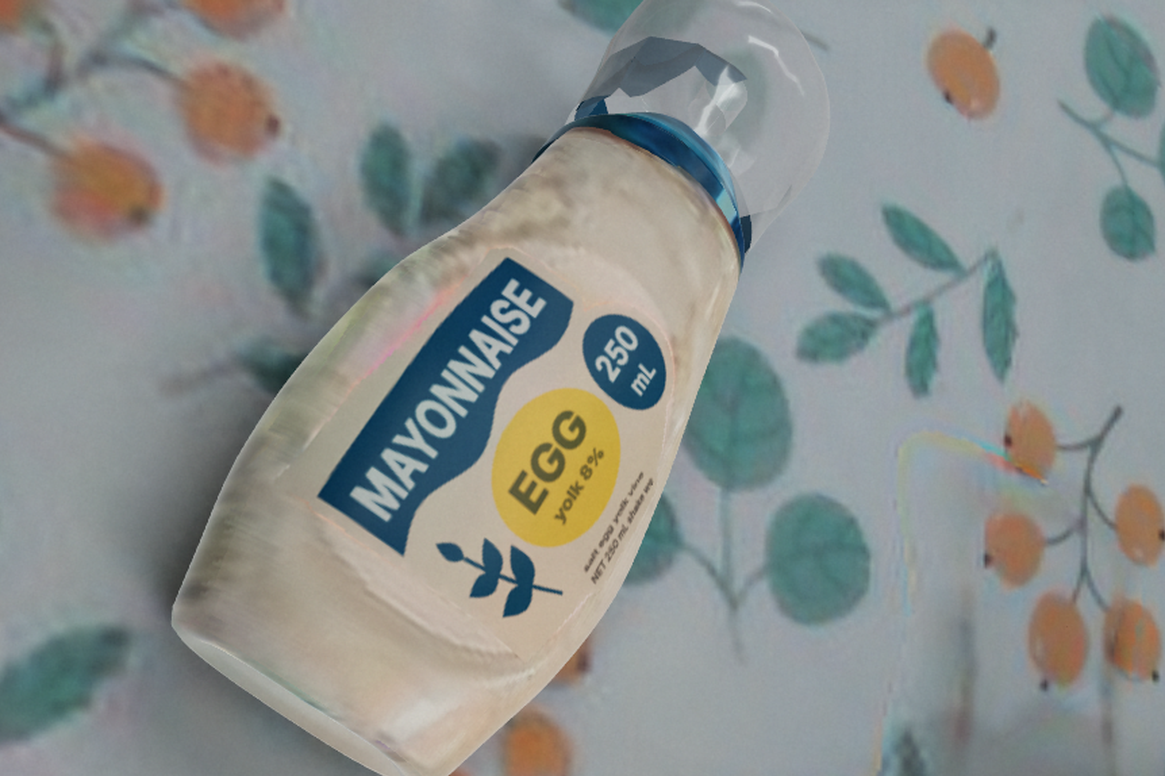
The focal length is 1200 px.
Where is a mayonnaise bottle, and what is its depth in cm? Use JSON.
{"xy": [323, 538], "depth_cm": 18.7}
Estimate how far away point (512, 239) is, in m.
0.211
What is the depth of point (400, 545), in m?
0.190
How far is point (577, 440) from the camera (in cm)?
20.9
